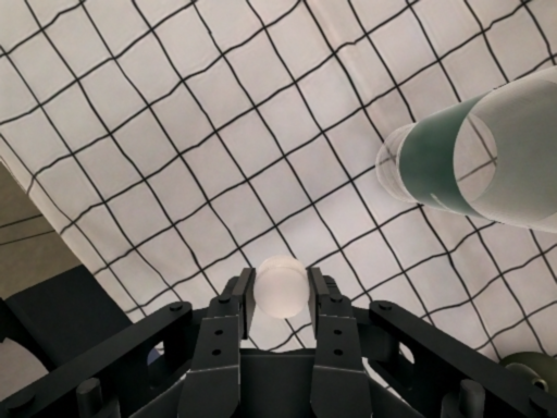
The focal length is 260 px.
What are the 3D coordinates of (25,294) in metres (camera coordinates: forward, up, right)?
(0.259, -0.084, -0.250)

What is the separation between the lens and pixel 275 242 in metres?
0.232

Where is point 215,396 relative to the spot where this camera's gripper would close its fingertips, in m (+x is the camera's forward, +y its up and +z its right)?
(-0.095, 0.006, -0.015)

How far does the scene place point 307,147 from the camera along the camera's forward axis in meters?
0.223

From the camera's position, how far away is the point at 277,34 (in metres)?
0.211

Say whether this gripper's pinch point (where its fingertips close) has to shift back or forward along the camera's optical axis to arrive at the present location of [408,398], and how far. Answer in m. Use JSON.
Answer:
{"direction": "back", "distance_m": 0.062}

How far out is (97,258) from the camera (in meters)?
0.237

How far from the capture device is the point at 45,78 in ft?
0.712

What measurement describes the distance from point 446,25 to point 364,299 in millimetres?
237

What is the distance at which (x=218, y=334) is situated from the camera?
0.266ft

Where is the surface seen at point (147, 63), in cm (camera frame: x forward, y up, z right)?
(21.5, 11.9, -10.8)

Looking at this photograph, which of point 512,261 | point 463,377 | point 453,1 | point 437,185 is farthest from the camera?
point 512,261

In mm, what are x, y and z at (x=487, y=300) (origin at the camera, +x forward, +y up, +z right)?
(232, -82, 186)

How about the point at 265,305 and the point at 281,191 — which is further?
the point at 281,191

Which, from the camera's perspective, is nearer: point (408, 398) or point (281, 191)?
point (408, 398)

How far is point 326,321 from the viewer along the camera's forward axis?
8.5 cm

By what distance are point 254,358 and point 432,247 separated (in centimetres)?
20.6

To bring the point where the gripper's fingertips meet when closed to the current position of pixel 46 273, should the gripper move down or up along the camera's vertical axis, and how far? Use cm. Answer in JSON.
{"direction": "down", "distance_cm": 21.0}

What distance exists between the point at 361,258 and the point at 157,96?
0.734 ft

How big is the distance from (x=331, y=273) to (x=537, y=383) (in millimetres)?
174

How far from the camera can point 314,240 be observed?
23.2 centimetres

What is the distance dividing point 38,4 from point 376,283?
365 millimetres

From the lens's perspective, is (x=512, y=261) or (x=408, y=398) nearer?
(x=408, y=398)

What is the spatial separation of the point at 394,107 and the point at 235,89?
132mm

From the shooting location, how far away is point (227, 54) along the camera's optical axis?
21.3cm

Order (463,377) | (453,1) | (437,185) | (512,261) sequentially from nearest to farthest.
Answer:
(463,377) < (437,185) < (453,1) < (512,261)

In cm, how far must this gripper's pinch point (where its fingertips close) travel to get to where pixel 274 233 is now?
8.6
